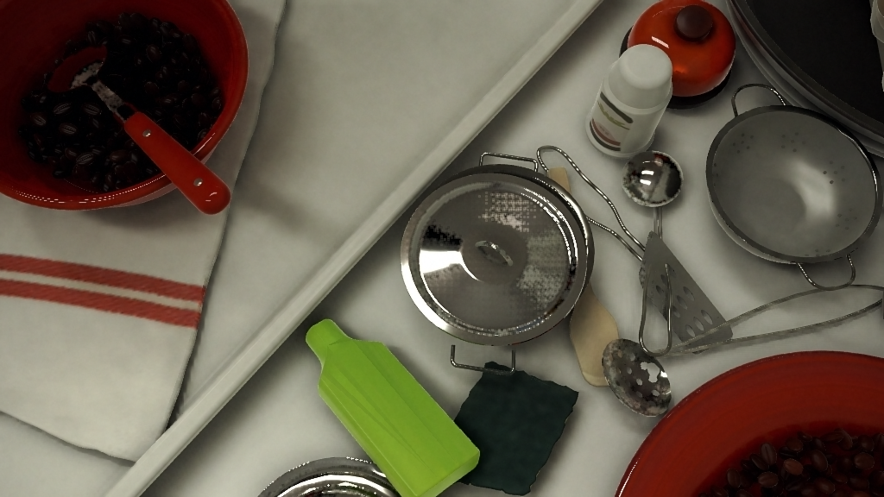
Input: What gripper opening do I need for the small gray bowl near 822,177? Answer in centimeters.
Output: ~9.8 cm.
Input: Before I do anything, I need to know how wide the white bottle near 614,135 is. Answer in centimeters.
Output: ~3.9 cm.
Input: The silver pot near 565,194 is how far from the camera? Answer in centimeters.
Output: ~45.7 cm.
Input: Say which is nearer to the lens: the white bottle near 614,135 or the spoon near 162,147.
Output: The spoon.
